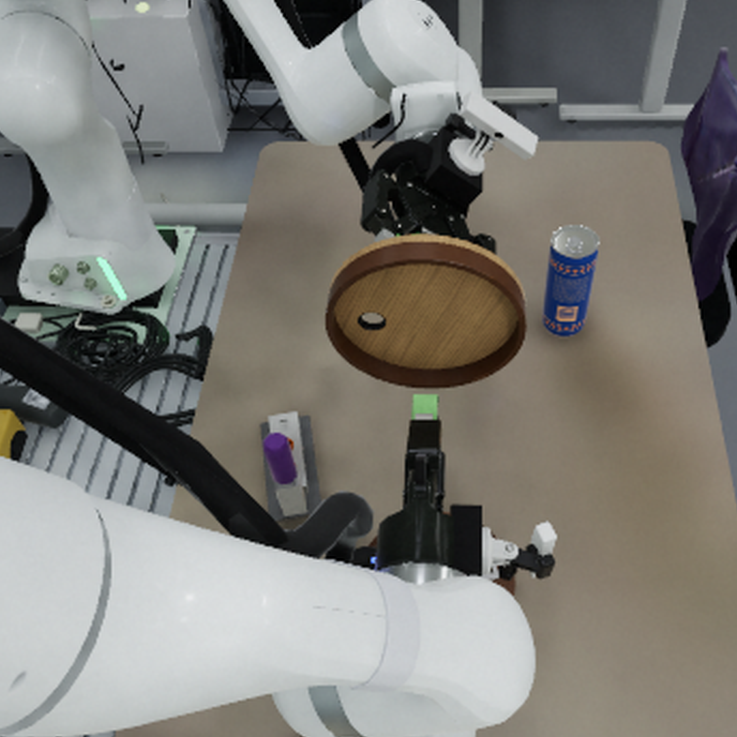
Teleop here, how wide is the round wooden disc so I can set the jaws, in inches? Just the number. 6.7
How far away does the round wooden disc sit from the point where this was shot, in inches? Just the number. 28.7
